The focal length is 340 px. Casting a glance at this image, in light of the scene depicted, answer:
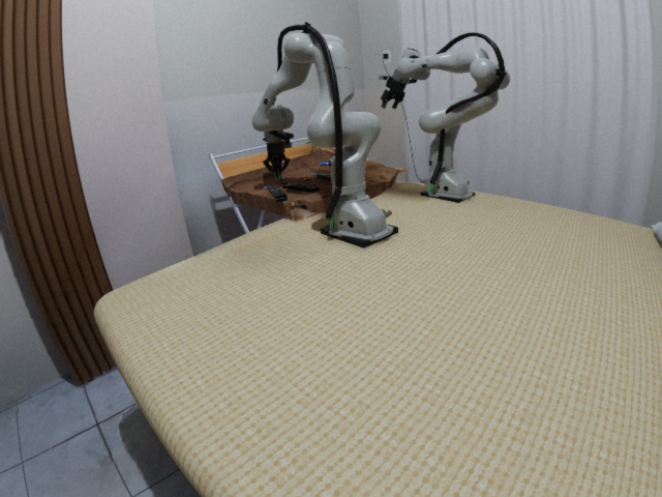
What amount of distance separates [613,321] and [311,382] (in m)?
0.67

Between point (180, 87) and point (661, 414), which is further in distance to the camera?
point (180, 87)

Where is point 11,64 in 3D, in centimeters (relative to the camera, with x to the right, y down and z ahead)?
(-139.1, -80.1, 86.3)

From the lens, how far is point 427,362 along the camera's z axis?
57.2 cm

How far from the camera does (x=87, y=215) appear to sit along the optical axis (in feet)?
4.30

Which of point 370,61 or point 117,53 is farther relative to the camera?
point 370,61

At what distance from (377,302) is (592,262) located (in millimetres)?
686

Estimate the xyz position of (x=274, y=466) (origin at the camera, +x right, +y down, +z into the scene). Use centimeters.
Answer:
(-7.7, 29.8, 39.8)

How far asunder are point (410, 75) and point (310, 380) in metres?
1.36

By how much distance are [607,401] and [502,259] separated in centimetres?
54.5

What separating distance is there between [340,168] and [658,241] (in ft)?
4.11

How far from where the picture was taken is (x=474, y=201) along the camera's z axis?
1.41 metres

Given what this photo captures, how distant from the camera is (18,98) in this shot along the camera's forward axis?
93.7 cm

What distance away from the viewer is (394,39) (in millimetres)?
2354

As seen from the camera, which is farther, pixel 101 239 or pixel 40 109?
pixel 101 239

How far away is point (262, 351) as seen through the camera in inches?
24.98

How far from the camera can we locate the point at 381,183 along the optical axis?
61.92 inches

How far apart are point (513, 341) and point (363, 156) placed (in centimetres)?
71.1

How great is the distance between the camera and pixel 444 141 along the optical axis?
54.10 inches

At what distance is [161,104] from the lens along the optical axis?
1.48 m

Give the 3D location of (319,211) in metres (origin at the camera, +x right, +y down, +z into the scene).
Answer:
(-0.048, -0.148, 1.375)

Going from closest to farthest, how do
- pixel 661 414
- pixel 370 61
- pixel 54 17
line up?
pixel 661 414 → pixel 54 17 → pixel 370 61

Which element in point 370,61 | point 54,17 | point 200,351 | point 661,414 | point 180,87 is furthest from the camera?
point 370,61
